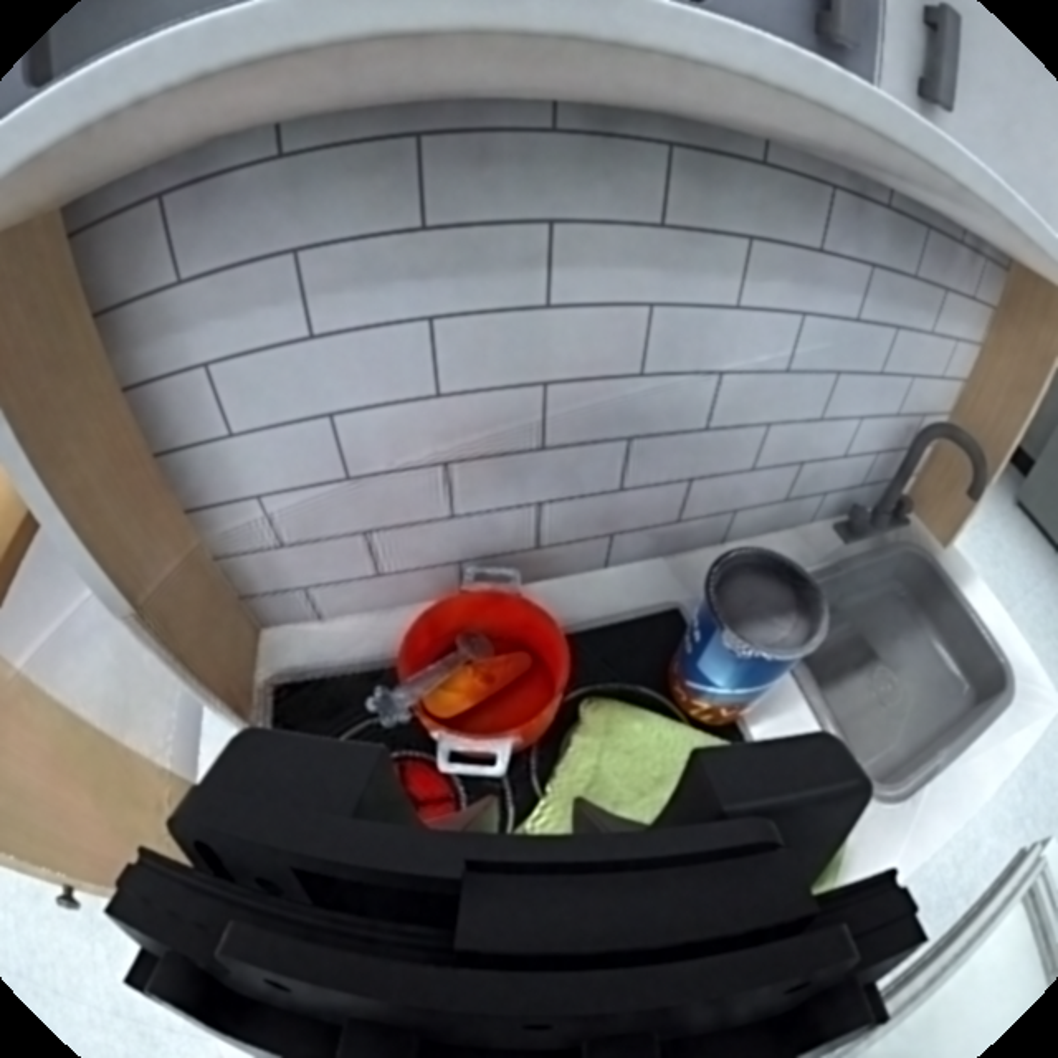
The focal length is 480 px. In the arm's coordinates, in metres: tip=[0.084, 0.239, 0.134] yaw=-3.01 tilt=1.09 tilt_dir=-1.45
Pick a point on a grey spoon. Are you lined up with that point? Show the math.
Grey spoon: pixel (395, 703)
Going straight down, the gripper lands at: (530, 835)
Offset right in the image ~ -0.060 m
Offset up in the image ~ 0.048 m
Image right, in the arm's axes = (cos(yaw), sin(yaw)) = (cos(-3.01), sin(-3.01)) = (-0.991, -0.131)
Image up, in the arm's axes = (-sin(yaw), cos(yaw)) = (0.131, -0.991)
Move = offset right * image right + offset up * image up = -0.060 * (-0.991, -0.131) + 0.048 * (0.131, -0.991) = (0.066, -0.040) m
New position = tip + move = (0.084, 0.239) + (0.066, -0.040) = (0.150, 0.199) m
Distance to move = sqrt(0.066**2 + (-0.040)**2) = 0.077 m
Lined up (within 0.02 m)? 0.077 >= 0.02, so no
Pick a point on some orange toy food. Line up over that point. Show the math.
Orange toy food: pixel (471, 681)
Going straight down, the gripper lands at: (530, 835)
Offset right in the image ~ -0.031 m
Offset up in the image ~ 0.076 m
Image right, in the arm's axes = (cos(yaw), sin(yaw)) = (cos(-3.01), sin(-3.01)) = (-0.991, -0.131)
Image up, in the arm's axes = (-sin(yaw), cos(yaw)) = (0.131, -0.991)
Move = offset right * image right + offset up * image up = -0.031 * (-0.991, -0.131) + 0.076 * (0.131, -0.991) = (0.041, -0.071) m
New position = tip + move = (0.084, 0.239) + (0.041, -0.071) = (0.125, 0.168) m
Distance to move = sqrt(0.041**2 + (-0.071)**2) = 0.082 m
Lined up to begin with (within 0.02 m)? 0.082 >= 0.02, so no
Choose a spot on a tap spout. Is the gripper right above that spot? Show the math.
Tap spout: pixel (956, 430)
Going straight down, the gripper lands at: (530, 835)
Offset right in the image ~ 0.322 m
Offset up in the image ~ 0.208 m
Image right, in the arm's axes = (cos(yaw), sin(yaw)) = (cos(-3.01), sin(-3.01)) = (-0.991, -0.131)
Image up, in the arm's axes = (-sin(yaw), cos(yaw)) = (0.131, -0.991)
Move = offset right * image right + offset up * image up = 0.322 * (-0.991, -0.131) + 0.208 * (0.131, -0.991) = (-0.292, -0.248) m
New position = tip + move = (0.084, 0.239) + (-0.292, -0.248) = (-0.208, -0.009) m
Distance to move = sqrt((-0.292)**2 + (-0.248)**2) = 0.383 m
Lined up (within 0.02 m)? 0.383 >= 0.02, so no
